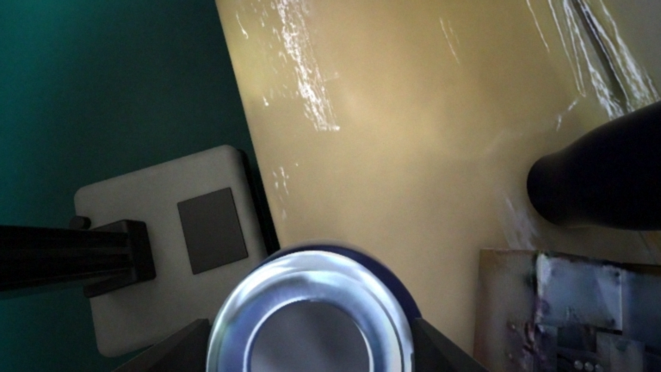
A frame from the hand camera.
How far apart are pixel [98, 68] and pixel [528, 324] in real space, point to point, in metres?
approx 1.460 m
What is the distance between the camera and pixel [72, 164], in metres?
About 1.047 m from the camera.
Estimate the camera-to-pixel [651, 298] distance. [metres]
Estimated at 0.167 m.
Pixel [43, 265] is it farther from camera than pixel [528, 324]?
Yes.
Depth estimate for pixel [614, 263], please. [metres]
The camera is 0.187 m from pixel [614, 263].
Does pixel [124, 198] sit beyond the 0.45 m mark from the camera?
Yes.
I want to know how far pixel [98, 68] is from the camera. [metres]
1.117 m, roughly.
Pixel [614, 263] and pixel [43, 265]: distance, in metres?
I get 0.737 m.
